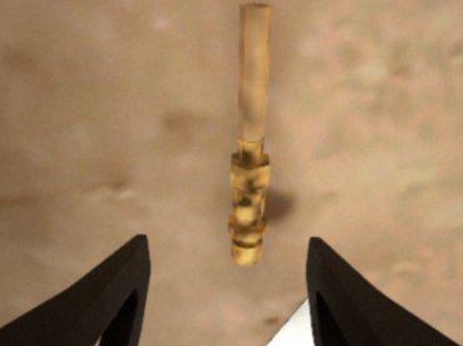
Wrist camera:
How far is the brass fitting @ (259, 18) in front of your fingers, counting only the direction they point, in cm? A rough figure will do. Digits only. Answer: 4
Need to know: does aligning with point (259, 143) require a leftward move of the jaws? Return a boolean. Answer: False
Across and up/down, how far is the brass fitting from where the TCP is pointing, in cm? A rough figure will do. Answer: 1 to the right, 6 up
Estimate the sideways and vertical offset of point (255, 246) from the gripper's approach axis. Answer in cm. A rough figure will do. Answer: 1 to the right, 3 down
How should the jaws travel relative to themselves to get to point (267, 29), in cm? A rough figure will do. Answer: 1 to the right, 6 up, 4 forward
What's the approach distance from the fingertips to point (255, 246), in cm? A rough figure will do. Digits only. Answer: 4
